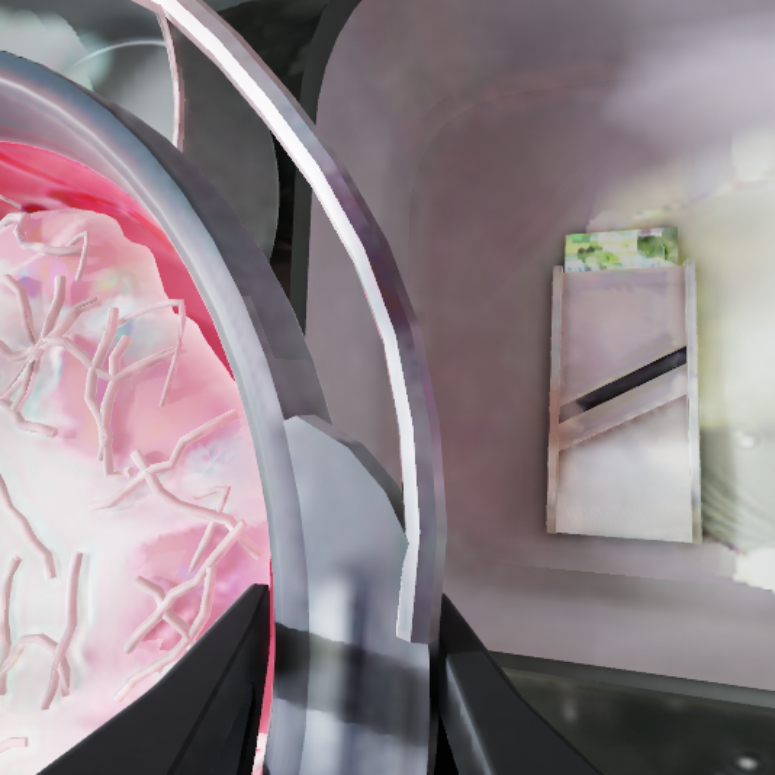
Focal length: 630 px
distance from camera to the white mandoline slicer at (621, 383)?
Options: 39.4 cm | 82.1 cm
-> 39.4 cm
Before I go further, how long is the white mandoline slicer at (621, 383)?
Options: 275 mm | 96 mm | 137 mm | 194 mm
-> 194 mm
